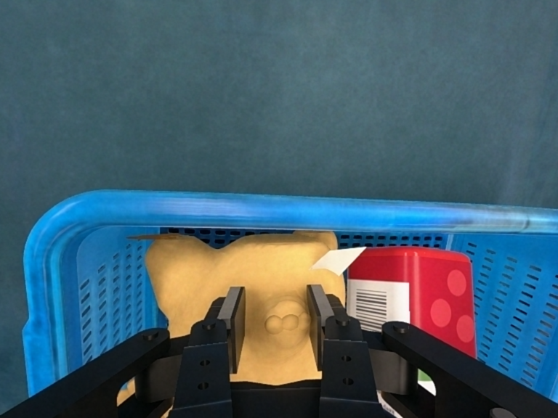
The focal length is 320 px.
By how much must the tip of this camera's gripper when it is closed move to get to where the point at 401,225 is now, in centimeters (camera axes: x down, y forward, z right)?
(-3.9, 2.0, 6.6)

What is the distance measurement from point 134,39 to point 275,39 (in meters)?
0.097

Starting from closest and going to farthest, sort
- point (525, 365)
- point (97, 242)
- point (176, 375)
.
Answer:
1. point (176, 375)
2. point (97, 242)
3. point (525, 365)

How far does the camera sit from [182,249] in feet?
0.601

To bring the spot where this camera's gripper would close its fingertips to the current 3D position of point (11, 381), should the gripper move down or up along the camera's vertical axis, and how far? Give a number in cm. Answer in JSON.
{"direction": "down", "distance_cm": 9.1}

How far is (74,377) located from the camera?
0.084 metres

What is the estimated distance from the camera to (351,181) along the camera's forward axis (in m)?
0.275

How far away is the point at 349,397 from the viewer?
0.222 feet

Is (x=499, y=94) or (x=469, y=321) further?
(x=499, y=94)

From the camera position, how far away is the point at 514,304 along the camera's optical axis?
0.845ft

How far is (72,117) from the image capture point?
8.66 inches

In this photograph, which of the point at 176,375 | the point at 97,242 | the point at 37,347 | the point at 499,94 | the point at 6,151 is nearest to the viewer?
the point at 176,375

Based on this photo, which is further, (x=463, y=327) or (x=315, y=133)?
(x=315, y=133)

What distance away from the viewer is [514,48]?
27.6cm

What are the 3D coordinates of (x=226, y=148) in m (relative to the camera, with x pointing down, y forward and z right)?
(-0.047, 0.246, -0.041)

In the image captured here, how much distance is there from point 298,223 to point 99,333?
129mm

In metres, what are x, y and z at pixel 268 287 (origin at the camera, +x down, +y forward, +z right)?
(0.038, 0.155, -0.005)

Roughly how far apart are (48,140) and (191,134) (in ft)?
0.314

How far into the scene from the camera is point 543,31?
277mm

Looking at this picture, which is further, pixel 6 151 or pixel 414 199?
pixel 414 199

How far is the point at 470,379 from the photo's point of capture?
0.080 meters

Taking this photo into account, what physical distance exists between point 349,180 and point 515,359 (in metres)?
0.195

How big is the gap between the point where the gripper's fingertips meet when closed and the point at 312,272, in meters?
0.026

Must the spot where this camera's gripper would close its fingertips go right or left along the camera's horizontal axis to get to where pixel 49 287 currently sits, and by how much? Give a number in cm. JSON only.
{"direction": "left", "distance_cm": 9.9}

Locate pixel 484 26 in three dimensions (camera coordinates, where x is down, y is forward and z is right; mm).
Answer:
(-151, 265, 171)

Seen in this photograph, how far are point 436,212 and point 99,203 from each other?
166mm

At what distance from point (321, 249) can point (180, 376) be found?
0.106 meters
